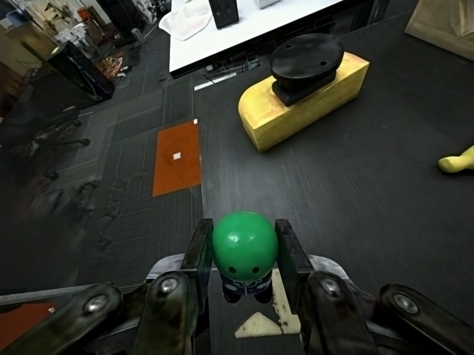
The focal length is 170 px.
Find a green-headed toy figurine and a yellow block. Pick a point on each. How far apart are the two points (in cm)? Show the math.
Green-headed toy figurine: at (242, 265), depth: about 7.3 cm
Yellow block: at (321, 77), depth: about 15.9 cm
Offset in the image plane: about 14.9 cm
Depth offset = 15.9 - 7.3 = 8.6 cm
Total distance = sqrt(offset in the image plane^2 + depth offset^2) = sqrt(14.9^2 + 8.6^2) = 17.2 cm
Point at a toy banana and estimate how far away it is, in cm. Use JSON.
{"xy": [465, 160], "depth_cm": 15.2}
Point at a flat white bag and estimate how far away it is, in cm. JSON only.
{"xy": [185, 17], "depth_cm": 71.4}
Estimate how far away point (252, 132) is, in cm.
20.4
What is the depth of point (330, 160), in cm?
20.1
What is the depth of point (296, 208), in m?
0.188
